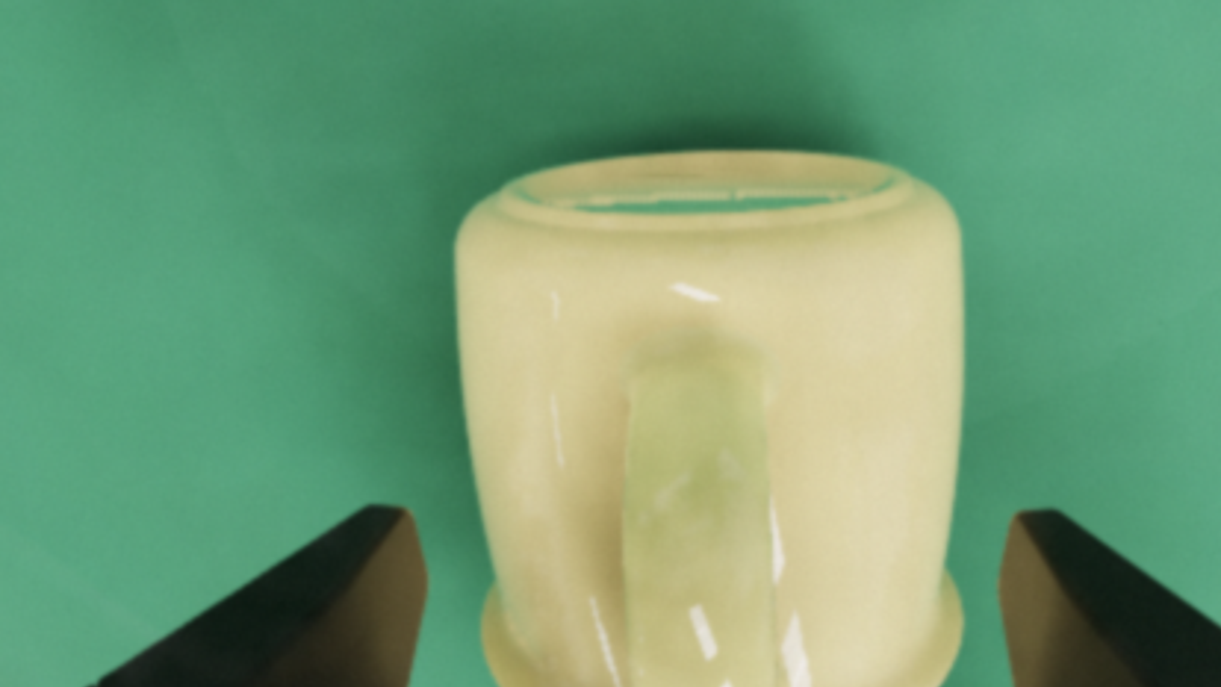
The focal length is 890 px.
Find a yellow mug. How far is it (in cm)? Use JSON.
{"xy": [670, 467], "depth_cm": 9.3}
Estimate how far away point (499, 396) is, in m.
0.12
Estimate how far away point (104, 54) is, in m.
0.18
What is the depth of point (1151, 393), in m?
0.21
